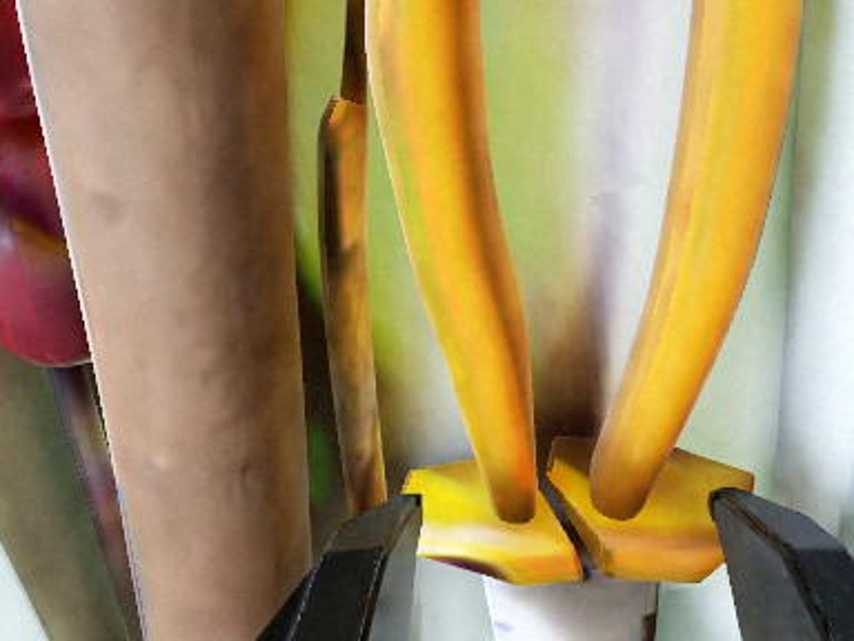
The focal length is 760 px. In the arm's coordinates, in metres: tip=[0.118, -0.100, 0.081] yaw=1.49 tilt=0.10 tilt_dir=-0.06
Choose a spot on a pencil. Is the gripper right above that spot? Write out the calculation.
Pencil: pixel (348, 265)
Going straight down, the gripper lands at: (557, 397)
Offset right in the image ≈ -0.035 m
Offset up in the image ≈ 0.030 m
Image right, in the arm's axes = (cos(yaw), sin(yaw)) = (cos(1.49), sin(1.49)) = (0.081, 0.997)
Image up, in the arm's axes = (-sin(yaw), cos(yaw)) = (-0.997, 0.081)
Move = offset right × image right + offset up × image up = -0.035 × (0.081, 0.997) + 0.030 × (-0.997, 0.081) = (-0.033, -0.032) m
New position = tip + move = (0.118, -0.100) + (-0.033, -0.032) = (0.085, -0.132) m
Distance to move = √((-0.033)² + (-0.032)²) = 0.046 m
Lined up (within 0.02 m)? 0.046 ≥ 0.02, so no
